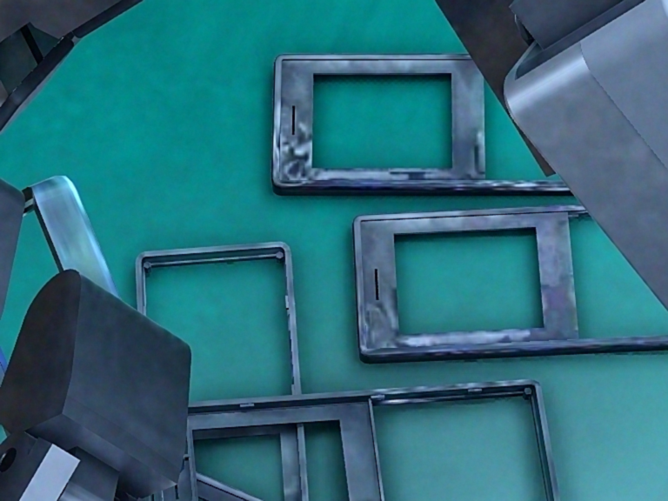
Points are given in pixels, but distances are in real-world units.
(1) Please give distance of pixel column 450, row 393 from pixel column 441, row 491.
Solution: As the crow flies, pixel column 450, row 393 to pixel column 441, row 491 is 0.032 m.
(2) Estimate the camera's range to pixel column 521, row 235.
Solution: From the viewpoint of this photo, pixel column 521, row 235 is 0.842 m away.
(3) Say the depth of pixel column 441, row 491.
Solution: The distance from the camera to pixel column 441, row 491 is 0.805 m.
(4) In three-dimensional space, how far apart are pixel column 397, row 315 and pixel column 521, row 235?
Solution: Pixel column 397, row 315 and pixel column 521, row 235 are 0.052 m apart.
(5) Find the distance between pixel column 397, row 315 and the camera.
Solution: The camera is separated from pixel column 397, row 315 by 0.824 m.
